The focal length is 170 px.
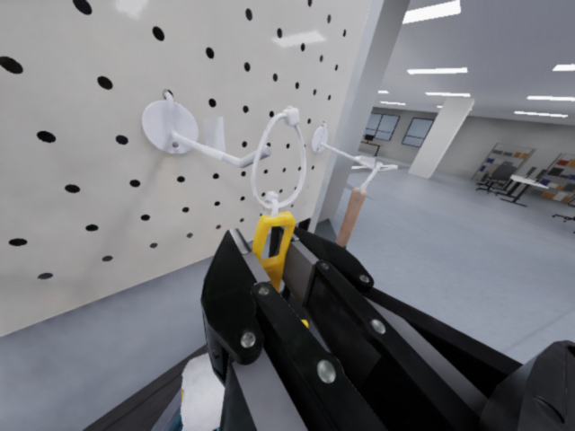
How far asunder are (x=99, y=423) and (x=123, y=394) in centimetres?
3.6

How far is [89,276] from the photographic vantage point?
0.423 ft

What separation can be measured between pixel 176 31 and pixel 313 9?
123mm

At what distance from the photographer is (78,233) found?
11.4 centimetres

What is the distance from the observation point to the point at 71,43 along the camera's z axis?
0.081m

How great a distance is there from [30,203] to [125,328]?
0.189m

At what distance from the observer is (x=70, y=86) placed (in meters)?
0.086

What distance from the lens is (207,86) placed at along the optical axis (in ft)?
0.406

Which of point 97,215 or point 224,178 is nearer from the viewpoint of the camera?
point 97,215

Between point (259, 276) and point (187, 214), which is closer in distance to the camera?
point (259, 276)

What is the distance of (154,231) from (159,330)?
0.639 ft

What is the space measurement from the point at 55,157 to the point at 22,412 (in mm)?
283

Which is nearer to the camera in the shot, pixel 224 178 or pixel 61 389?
pixel 224 178

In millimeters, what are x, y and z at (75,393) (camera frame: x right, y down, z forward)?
(-252, 211, 202)

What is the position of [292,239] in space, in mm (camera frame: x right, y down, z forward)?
(2, 12, 84)

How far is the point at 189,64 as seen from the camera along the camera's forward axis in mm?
112

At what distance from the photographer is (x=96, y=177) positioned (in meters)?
0.107

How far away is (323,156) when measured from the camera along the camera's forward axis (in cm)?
25.9

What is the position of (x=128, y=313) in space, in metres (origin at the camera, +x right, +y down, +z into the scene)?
(-0.187, 0.116, 0.200)

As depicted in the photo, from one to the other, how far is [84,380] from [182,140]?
31.3cm

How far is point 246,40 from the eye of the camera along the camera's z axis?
127 millimetres

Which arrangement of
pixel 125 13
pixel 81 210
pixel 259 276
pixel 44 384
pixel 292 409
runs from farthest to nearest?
pixel 44 384
pixel 81 210
pixel 125 13
pixel 259 276
pixel 292 409

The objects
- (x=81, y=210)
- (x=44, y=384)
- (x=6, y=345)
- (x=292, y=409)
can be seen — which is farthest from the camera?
(x=44, y=384)
